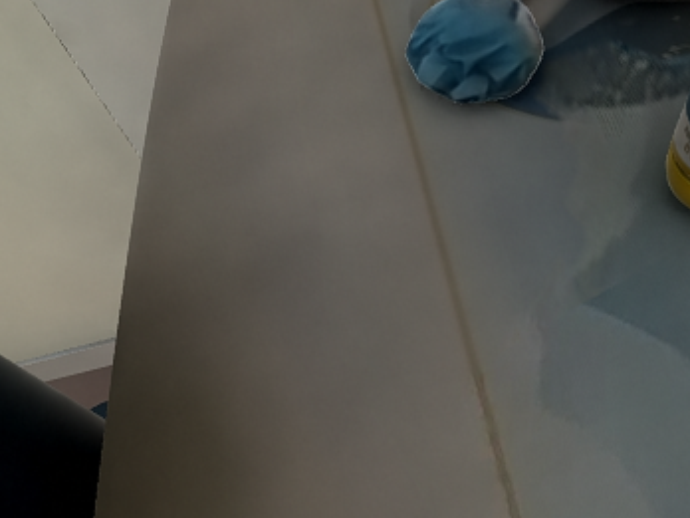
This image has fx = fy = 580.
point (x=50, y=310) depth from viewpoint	102.2 centimetres
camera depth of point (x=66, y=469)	30.3 centimetres
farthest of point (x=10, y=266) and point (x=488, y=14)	Point (x=10, y=266)
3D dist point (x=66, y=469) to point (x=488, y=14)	35.1 centimetres
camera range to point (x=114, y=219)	86.8 centimetres
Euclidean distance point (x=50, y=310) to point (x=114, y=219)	29.1 centimetres
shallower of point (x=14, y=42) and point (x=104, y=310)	Point (x=14, y=42)
